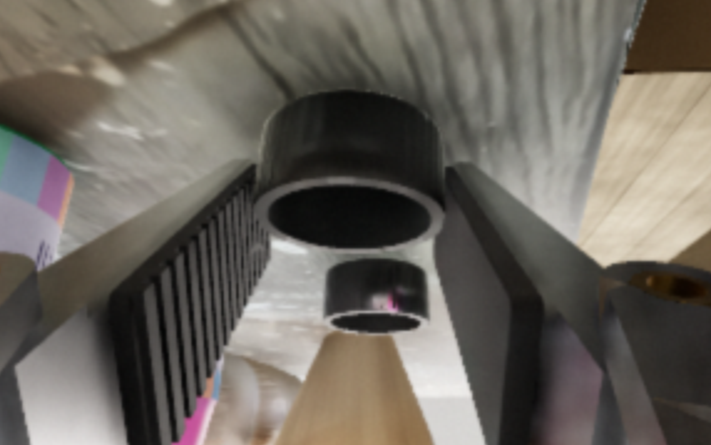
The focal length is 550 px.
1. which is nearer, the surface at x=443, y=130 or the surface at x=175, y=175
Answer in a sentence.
Of the surface at x=443, y=130 and the surface at x=175, y=175, the camera is closer to the surface at x=443, y=130.
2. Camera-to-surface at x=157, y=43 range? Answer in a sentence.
The distance between the lens and the surface at x=157, y=43 is 8.5 cm.
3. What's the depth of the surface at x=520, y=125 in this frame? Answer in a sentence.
The distance from the camera to the surface at x=520, y=125 comes out to 10.2 cm.
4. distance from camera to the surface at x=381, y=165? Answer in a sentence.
The photo places the surface at x=381, y=165 at a depth of 8.6 cm.
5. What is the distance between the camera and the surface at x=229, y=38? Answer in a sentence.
From the viewpoint of this photo, the surface at x=229, y=38 is 8.3 cm away.
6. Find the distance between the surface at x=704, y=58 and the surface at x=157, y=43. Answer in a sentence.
Taking depth into account, the surface at x=704, y=58 and the surface at x=157, y=43 are 92.5 cm apart.
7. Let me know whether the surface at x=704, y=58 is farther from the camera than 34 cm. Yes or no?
yes
